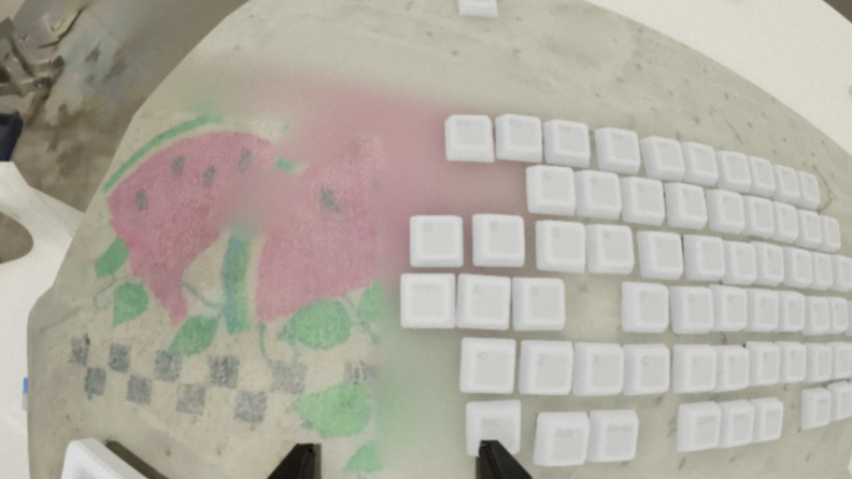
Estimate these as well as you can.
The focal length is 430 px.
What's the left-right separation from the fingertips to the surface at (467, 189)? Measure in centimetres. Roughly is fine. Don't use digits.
Right by two centimetres
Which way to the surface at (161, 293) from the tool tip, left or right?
Left
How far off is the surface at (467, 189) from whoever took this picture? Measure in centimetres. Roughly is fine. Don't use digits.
Thirteen centimetres
